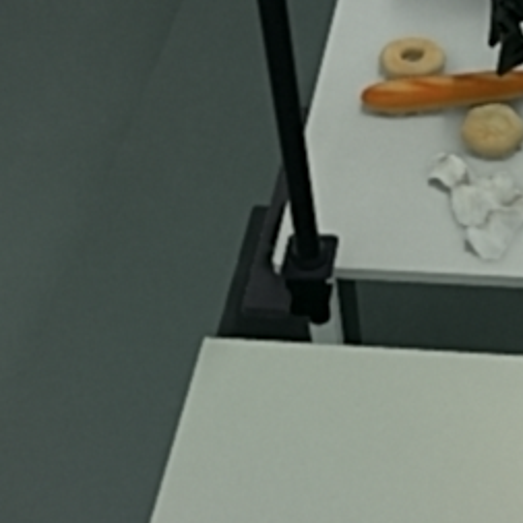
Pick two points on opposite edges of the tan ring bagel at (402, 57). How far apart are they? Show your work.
True size ≈ 11.4 cm
Edges: (378, 57), (446, 57)
Size in the image = 446 − 378 = 68 px
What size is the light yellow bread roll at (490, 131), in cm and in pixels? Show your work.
True size ≈ 8.8 cm
Edges: (473, 149), (512, 110)
Size in the image = √((512 − 473)² + (149 − 110)²) = 55 px
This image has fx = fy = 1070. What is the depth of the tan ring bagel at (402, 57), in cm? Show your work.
Depth = focal length × true size / size in the image = 1070 × 11.4 / 68 = 179.4 cm
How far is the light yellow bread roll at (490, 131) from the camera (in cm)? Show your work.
Depth = focal length × true size / size in the image = 1070 × 8.8 / 55 = 171.2 cm
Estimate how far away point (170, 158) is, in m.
2.848
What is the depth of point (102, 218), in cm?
270.7
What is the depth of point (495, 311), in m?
2.431
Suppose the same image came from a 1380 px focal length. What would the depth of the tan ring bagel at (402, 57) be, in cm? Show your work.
Depth = focal length × true size / size in the image = 1380 × 11.4 / 68 = 231.4 cm
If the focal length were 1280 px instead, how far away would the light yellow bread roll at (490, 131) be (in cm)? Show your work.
Depth = focal length × true size / size in the image = 1280 × 8.8 / 55 = 204.8 cm
